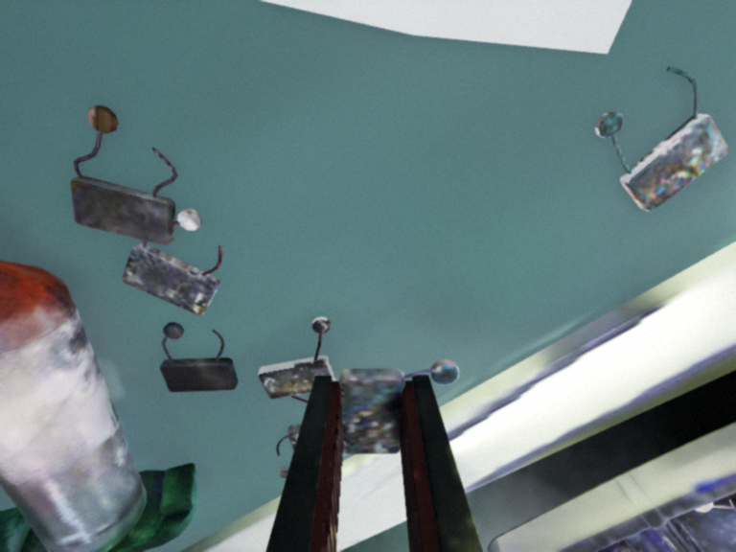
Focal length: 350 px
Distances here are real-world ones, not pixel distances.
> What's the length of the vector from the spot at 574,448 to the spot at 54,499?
24.1 cm.
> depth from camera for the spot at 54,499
13.1 cm.
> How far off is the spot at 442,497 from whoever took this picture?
6.7 cm.
